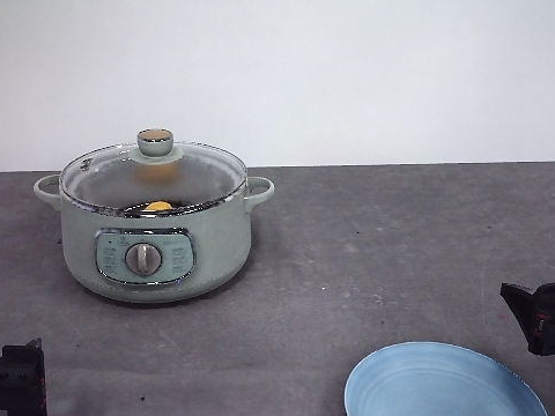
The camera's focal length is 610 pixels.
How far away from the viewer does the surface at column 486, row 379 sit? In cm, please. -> Roughly 64.6 centimeters.
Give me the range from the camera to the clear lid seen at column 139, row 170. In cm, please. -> Roughly 75.1 centimeters.
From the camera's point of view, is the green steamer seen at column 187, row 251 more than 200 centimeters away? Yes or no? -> No.
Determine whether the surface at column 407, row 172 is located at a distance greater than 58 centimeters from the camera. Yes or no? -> Yes.
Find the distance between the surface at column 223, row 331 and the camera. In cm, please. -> Roughly 72.9 centimeters.
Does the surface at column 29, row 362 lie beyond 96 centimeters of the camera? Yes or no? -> No.
